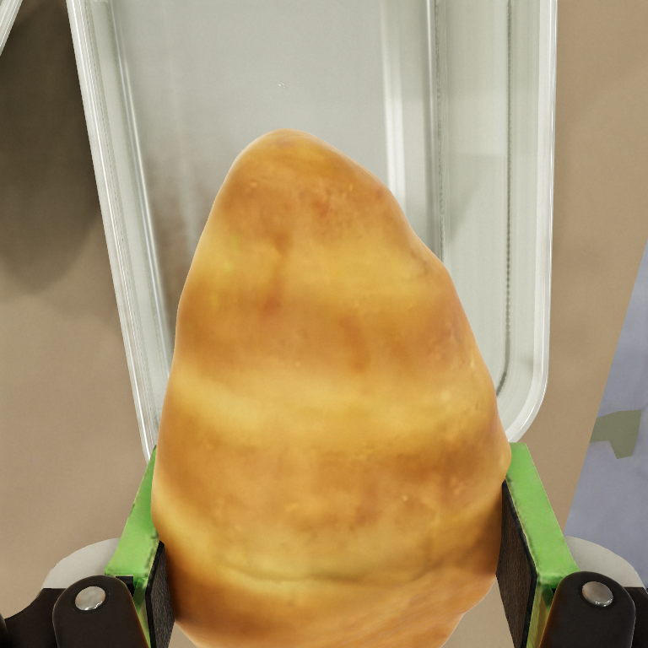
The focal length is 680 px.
Which object has the greater depth, the point at column 365, row 357 or the point at column 197, row 107? -> the point at column 197, row 107
Is the point at column 105, row 625 less than 18 centimetres out from the lens? -> yep
Let me know the depth of the brown bread at column 371, row 496. -> roughly 11.2 centimetres
Is the point at column 127, row 214 less than 34 centimetres from the camera? -> yep
